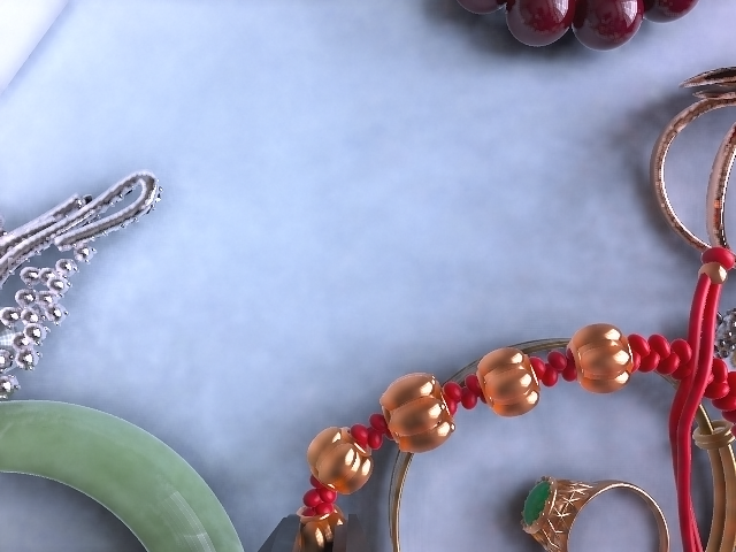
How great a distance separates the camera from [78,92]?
0.413 ft

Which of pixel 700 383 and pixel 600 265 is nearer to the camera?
pixel 700 383

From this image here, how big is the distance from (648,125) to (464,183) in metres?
0.04

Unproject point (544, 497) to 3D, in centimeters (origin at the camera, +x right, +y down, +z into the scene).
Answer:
(3.1, 3.8, 11.2)

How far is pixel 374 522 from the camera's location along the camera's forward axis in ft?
0.39

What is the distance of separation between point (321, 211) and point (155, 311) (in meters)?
0.04

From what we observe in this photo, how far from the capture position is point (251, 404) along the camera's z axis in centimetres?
12.1

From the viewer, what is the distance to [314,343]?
0.12 meters

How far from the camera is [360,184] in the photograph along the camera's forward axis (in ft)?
0.41

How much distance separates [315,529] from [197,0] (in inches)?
3.97

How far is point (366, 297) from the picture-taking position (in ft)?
0.40

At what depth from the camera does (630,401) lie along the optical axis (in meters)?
0.12

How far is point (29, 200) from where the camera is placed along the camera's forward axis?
0.12 meters

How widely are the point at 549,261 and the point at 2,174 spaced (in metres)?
0.11

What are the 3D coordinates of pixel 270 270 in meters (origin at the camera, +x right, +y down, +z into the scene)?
(-0.019, -0.001, 0.123)

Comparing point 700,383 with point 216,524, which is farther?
point 216,524

